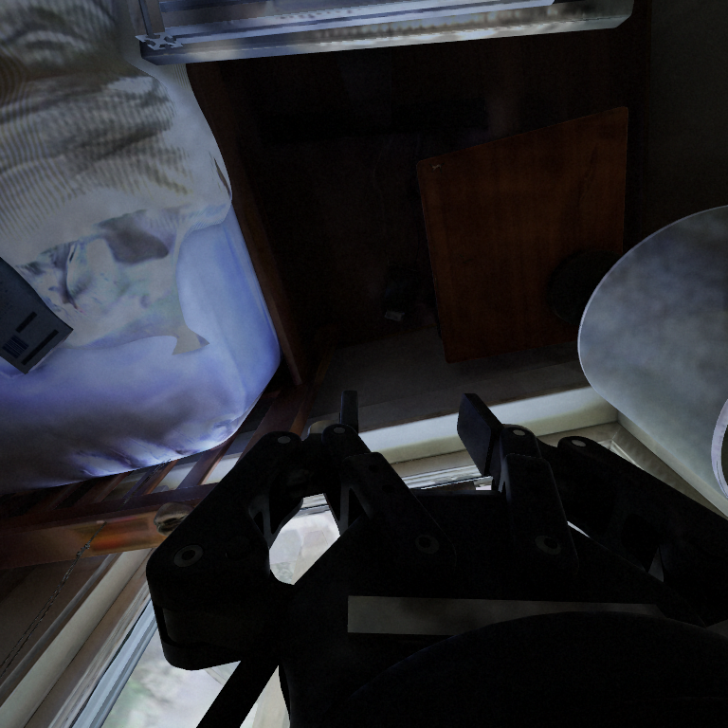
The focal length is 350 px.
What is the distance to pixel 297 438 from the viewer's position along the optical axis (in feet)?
0.383

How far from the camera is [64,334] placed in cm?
48.1

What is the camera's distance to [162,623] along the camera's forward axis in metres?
0.074

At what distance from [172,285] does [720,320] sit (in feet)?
1.943

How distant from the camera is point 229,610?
0.070 m

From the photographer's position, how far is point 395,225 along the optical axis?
1.159 metres

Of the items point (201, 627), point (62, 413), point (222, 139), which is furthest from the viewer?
point (222, 139)

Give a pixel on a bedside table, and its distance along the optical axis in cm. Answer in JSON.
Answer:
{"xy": [552, 195], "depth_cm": 65.8}

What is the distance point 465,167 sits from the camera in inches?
25.53

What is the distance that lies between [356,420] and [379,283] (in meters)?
1.142

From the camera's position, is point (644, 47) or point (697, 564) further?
point (644, 47)

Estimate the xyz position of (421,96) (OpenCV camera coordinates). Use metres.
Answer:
(0.167, -0.779, 1.022)

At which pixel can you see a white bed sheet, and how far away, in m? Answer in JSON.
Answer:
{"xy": [109, 406], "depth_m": 0.557}

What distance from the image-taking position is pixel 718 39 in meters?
0.771

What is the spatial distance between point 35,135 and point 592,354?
0.669 m

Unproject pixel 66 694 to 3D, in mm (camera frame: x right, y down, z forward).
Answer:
(-383, 425, 452)

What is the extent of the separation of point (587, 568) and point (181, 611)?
0.084 meters

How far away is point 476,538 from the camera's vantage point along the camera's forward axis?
0.269 ft

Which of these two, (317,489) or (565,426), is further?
(565,426)
